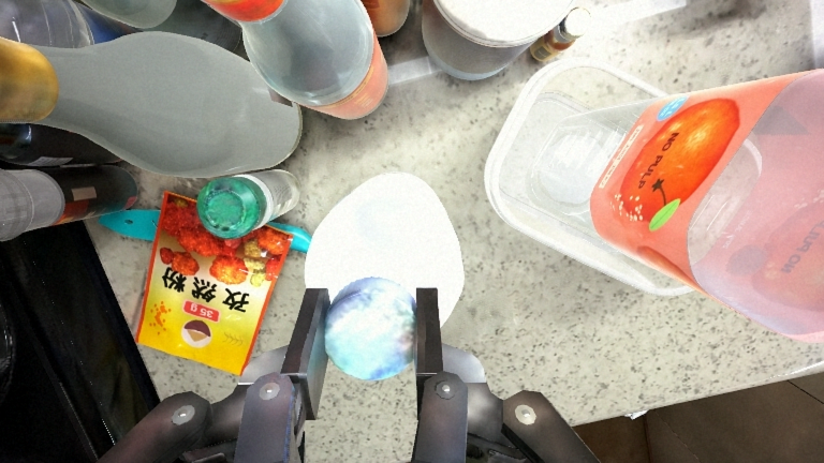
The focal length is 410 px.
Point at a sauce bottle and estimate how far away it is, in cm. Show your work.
Position in the image: (350, 72)
Endpoints: (263, 79), (376, 38)
Size in pixels = sqrt((376 - 263)^2 + (79 - 38)^2) = 120 px
True size: about 6.5 cm
Depth = focal length * true size / size in pixels = 410 * 6.5 / 120 = 22.2 cm
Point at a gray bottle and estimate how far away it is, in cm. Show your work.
Position in the image: (158, 84)
Endpoints: (151, 31), (151, 171)
Size in pixels = 171 - 31 = 140 px
True size: about 7.1 cm
Depth = focal length * true size / size in pixels = 410 * 7.1 / 140 = 20.8 cm
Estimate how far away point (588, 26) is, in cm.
27.8
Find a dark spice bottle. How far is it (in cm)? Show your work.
Position in the image: (94, 196)
Endpoints: (69, 167), (80, 219)
Size in pixels = sqrt((80 - 69)^2 + (219 - 167)^2) = 53 px
True size: about 4.0 cm
Depth = focal length * true size / size in pixels = 410 * 4.0 / 53 = 30.9 cm
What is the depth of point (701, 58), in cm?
35.5
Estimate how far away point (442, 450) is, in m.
0.090
